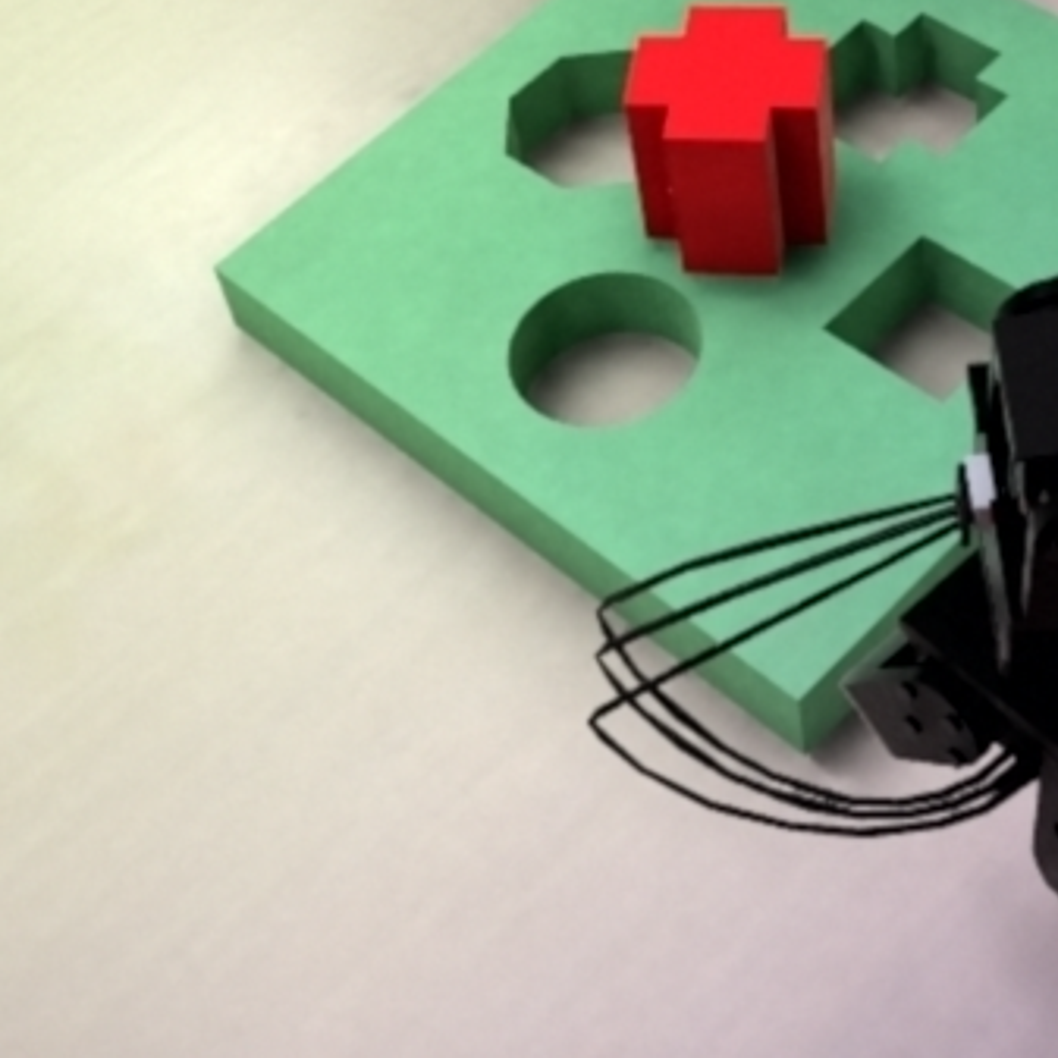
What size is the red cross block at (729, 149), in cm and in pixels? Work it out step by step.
Physical size ≈ 5.6 cm
Edge pixels: (729, 7), (729, 276)
Size in pixels = 276 - 7 = 269 px
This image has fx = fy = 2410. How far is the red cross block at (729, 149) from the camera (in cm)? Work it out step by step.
Distance from the camera = focal length * physical size / size in pixels = 2410 * 5.6 / 269 = 50.2 cm
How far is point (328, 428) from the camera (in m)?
0.53
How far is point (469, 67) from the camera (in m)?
0.57
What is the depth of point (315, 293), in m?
0.53
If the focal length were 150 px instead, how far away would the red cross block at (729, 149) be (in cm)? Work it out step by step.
Distance from the camera = focal length * physical size / size in pixels = 150 * 5.6 / 269 = 3.1 cm
